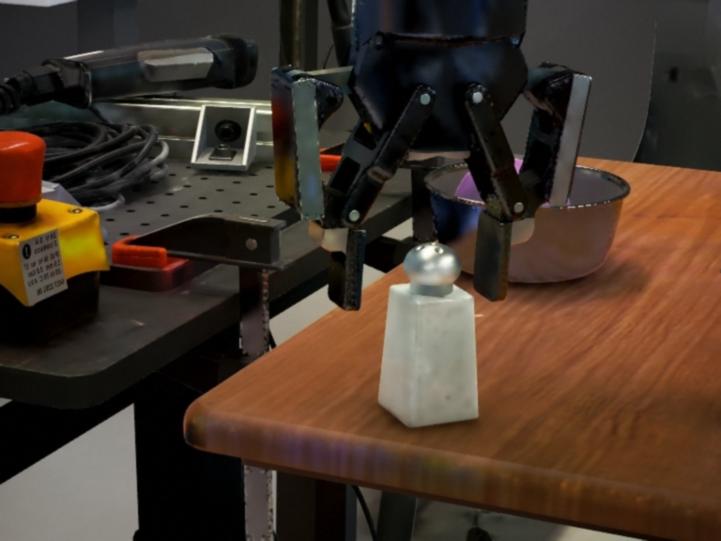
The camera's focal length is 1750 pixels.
### What's the spatial distance between the point at (566, 494) and the white shaker at (418, 361), in inches? Just the number.
3.6

### Who's farther from the camera here, the white shaker at (418, 361) or the coiled grey cable at (152, 177)?
coiled grey cable

### Check the photo: how much farther is the point at (527, 528) than the point at (510, 225), in inches? Just the number.
67.6

